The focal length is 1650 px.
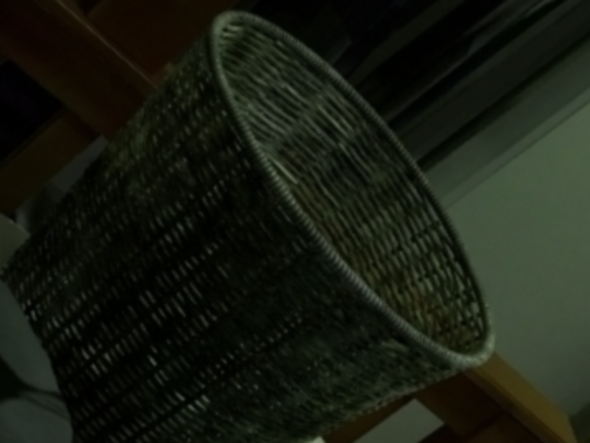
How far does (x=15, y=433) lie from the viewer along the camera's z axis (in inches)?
35.35

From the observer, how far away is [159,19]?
1237 mm

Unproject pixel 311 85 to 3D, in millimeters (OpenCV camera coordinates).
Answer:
(12, -96, 1172)

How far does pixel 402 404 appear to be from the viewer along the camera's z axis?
1.50m

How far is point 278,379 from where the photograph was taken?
0.99 meters

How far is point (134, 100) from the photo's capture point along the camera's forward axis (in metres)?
1.28

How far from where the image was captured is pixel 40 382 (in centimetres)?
93.7

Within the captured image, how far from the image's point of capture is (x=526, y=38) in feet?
7.95

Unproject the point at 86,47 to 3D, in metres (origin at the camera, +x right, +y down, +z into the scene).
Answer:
(-0.158, -0.133, 1.254)

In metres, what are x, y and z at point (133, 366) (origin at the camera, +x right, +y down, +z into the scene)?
(-0.099, 0.089, 1.007)

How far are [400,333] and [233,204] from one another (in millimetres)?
122

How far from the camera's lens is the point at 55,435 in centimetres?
92.9

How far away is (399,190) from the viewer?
1.19 m
